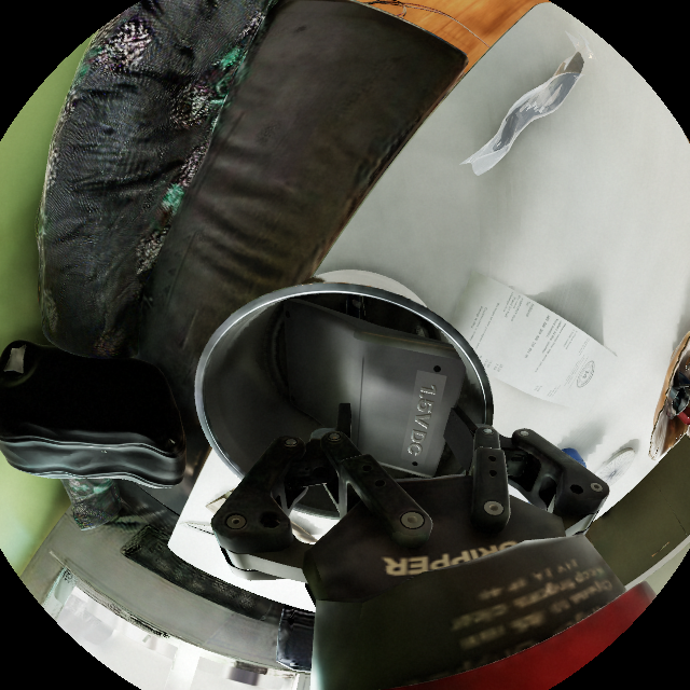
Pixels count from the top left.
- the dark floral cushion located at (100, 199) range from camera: 26.1 centimetres.
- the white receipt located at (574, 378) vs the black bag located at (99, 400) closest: The white receipt.
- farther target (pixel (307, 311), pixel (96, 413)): Pixel (96, 413).
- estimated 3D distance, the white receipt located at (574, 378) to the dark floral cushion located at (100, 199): 66.2 centimetres.
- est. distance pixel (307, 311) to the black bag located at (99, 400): 49.0 centimetres.
